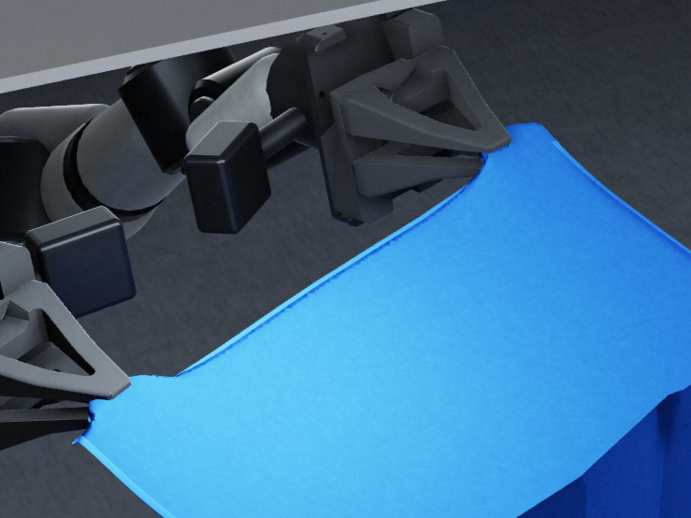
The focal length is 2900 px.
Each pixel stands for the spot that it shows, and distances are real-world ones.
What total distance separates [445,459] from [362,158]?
0.23m

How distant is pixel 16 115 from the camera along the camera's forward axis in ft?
5.91

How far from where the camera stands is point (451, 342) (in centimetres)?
126.8

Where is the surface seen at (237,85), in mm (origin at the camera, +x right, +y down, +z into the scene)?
(-55, -87, 1460)

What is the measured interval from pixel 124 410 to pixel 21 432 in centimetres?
5.0

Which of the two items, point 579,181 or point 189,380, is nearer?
point 189,380

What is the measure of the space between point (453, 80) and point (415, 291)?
5.61 inches

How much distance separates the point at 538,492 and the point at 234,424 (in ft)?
0.43

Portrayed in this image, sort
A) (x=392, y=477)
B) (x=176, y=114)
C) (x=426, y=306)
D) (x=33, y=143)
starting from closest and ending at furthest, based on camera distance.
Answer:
1. (x=392, y=477)
2. (x=426, y=306)
3. (x=176, y=114)
4. (x=33, y=143)

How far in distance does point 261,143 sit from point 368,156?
0.05 m

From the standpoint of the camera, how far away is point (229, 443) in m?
1.21

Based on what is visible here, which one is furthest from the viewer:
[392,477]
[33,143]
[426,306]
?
[33,143]

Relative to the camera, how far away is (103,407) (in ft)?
3.92

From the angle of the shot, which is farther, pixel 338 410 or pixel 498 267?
pixel 498 267

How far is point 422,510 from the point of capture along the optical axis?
1193 mm

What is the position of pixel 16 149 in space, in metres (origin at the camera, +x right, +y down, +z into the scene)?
(-0.201, -0.067, 1.773)

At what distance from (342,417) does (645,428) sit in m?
0.14

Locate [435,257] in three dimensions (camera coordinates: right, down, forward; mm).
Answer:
(41, -1, 1307)

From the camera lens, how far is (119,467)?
118.2 cm

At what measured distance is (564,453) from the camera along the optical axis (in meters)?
1.23

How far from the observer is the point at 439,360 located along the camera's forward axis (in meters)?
1.26

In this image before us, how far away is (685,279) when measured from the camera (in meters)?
1.32

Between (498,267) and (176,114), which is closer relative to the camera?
(498,267)
